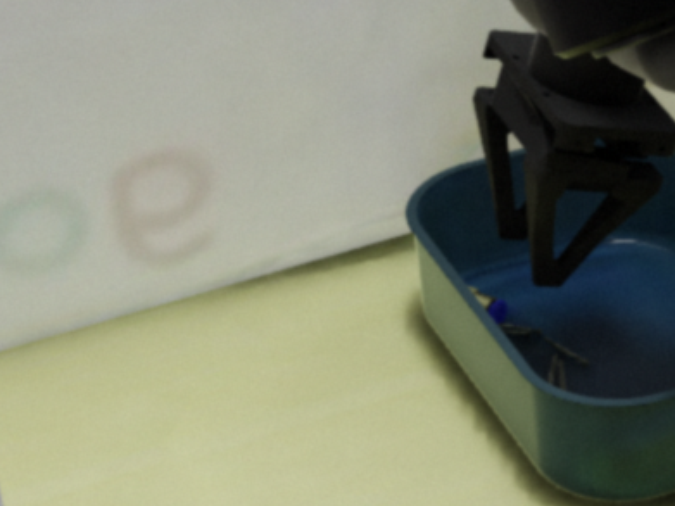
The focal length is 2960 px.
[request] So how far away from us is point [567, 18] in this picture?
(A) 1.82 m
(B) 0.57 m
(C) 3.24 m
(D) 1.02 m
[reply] D
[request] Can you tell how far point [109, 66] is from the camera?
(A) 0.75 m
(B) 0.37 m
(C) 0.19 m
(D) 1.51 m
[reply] D
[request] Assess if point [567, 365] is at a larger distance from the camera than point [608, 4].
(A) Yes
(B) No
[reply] A
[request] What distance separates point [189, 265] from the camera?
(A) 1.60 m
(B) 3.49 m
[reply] A
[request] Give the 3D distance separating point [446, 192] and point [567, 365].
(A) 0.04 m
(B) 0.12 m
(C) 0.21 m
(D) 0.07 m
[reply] B
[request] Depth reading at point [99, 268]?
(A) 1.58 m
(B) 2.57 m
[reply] A
